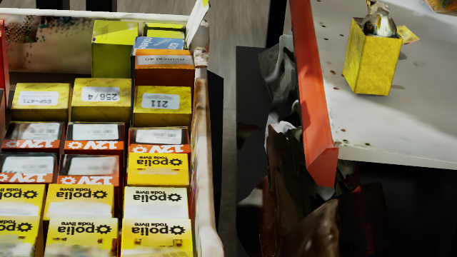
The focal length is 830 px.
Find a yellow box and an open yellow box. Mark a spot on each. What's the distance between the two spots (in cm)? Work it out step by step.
Yellow box: pixel (58, 195), depth ≈ 70.2 cm
Open yellow box: pixel (368, 63), depth ≈ 99.4 cm
Offset in the image plane ≈ 33.8 cm
Depth offset = 99.4 - 70.2 = 29.2 cm
Straight-line distance = √(offset in the image plane² + depth offset²) = √(33.8² + 29.2²) = 44.7 cm
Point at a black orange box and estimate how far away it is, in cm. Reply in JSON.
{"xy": [87, 167], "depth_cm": 74.5}
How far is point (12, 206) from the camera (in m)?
0.686
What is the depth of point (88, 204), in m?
0.694
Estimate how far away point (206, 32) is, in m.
1.034
